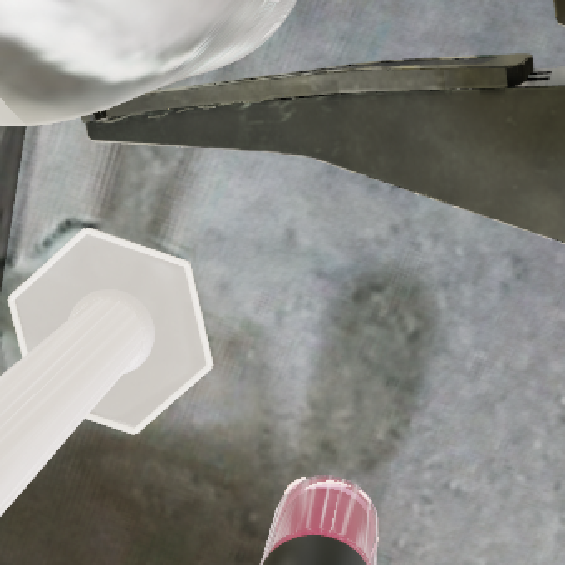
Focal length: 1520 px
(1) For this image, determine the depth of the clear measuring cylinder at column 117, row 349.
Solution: 31.5 centimetres
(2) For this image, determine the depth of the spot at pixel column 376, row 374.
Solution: 35.0 centimetres
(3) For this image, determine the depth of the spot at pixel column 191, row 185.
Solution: 34.7 centimetres
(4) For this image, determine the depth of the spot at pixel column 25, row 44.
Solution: 16.4 centimetres
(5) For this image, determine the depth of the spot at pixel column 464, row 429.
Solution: 35.0 centimetres
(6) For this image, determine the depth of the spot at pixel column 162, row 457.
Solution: 35.7 centimetres
